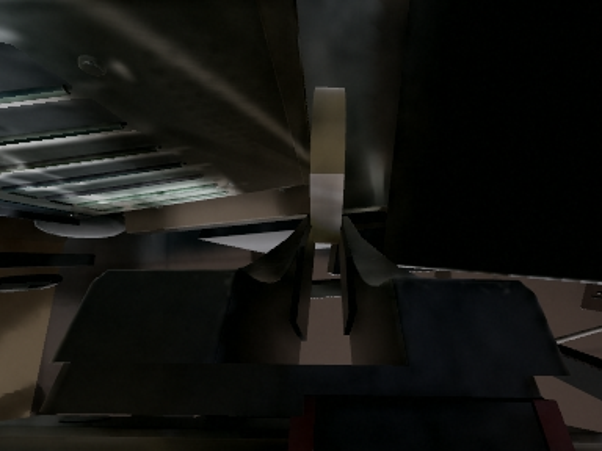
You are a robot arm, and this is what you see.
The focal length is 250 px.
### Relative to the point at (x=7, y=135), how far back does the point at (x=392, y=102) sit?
It's 10.5 centimetres deeper.

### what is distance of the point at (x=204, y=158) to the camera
Roughly 13.3 centimetres.

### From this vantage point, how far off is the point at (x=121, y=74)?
Approximately 7.5 centimetres.

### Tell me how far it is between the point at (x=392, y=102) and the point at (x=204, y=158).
16.7 centimetres or so.

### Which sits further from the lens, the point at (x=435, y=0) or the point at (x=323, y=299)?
The point at (x=323, y=299) is more distant.

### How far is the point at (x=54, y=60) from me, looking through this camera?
Maybe 6.9 centimetres.

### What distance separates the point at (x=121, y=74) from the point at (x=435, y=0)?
Just about 18.0 centimetres.

